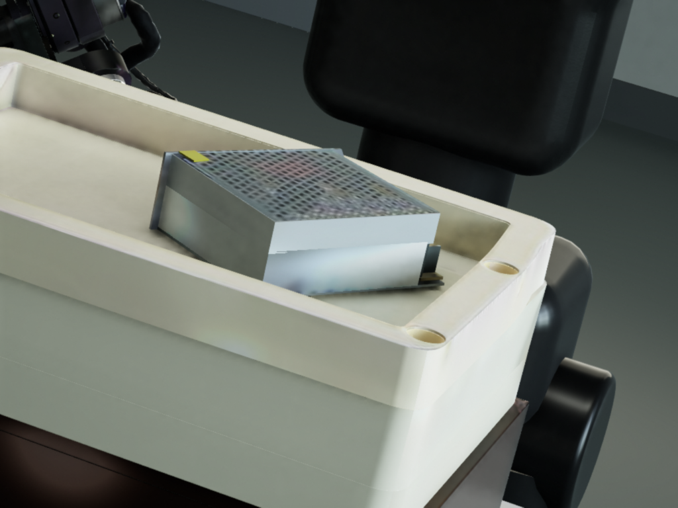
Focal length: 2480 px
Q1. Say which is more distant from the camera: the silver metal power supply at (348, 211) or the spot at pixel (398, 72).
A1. the spot at pixel (398, 72)

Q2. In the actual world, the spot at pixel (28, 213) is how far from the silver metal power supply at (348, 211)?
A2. approximately 0.16 meters

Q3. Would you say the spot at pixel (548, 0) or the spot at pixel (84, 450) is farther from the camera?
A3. the spot at pixel (548, 0)

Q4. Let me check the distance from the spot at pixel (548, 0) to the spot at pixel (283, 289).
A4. approximately 0.69 meters

